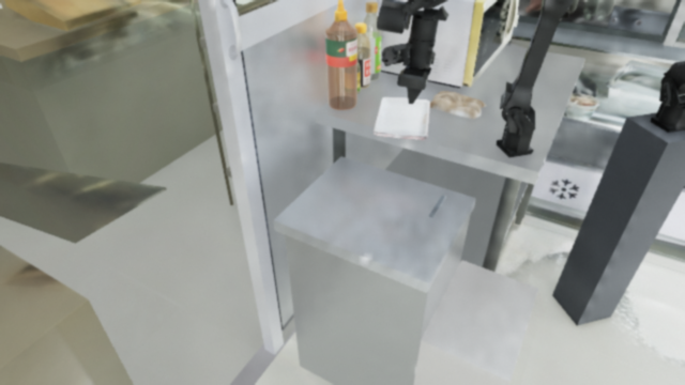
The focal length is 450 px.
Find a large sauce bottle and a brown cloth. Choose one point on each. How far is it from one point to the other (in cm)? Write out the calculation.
Large sauce bottle: pixel (344, 66), depth ≈ 119.6 cm
Brown cloth: pixel (466, 107), depth ≈ 123.3 cm
Gap in the image plane ≈ 34.6 cm
Depth gap = 123.3 - 119.6 = 3.7 cm
Distance = sqrt(gap in the image plane^2 + depth gap^2) = sqrt(34.6^2 + 3.7^2) = 34.8 cm
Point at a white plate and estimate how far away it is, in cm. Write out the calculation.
Pixel: (400, 119)
Edges: (378, 114), (428, 118)
Size in pixels = sqrt((428 - 378)^2 + (118 - 114)^2) = 50 px
True size ≈ 13.5 cm
Depth = focal length * true size / size in pixels = 450 * 13.5 / 50 = 121.5 cm
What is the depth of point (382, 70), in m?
1.454
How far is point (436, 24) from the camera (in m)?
0.980
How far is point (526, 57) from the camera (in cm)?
96.3
